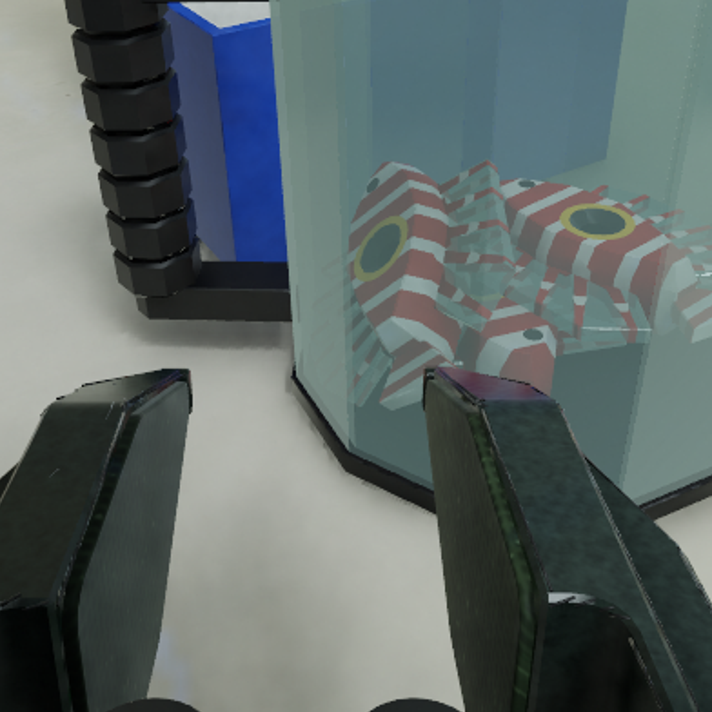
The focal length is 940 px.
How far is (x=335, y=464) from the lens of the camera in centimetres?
19.9

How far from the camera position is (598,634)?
0.065m

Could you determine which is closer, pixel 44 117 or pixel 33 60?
pixel 44 117

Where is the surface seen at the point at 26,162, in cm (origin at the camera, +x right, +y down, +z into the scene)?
(-11.4, -6.6, 31.6)

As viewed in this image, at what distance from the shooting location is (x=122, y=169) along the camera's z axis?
18.9cm

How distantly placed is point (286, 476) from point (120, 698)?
117 millimetres

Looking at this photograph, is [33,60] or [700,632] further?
[33,60]

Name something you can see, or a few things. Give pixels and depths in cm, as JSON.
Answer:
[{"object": "transparent cylindrical container", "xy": [504, 113], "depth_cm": 13.2}]

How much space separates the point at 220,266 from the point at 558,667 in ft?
0.530

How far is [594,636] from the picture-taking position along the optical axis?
6.5 cm

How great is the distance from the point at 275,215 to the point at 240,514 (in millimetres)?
91

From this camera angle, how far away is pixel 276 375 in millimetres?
222

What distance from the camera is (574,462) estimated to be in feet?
0.256

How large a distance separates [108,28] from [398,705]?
160 mm

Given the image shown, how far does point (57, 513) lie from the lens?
71 mm

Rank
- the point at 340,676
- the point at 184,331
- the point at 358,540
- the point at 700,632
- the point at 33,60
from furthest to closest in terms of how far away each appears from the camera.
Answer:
the point at 33,60 > the point at 184,331 > the point at 358,540 > the point at 340,676 > the point at 700,632

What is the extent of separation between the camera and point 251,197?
24.1 cm

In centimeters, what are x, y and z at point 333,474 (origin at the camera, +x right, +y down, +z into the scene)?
(-0.5, 2.4, 19.6)
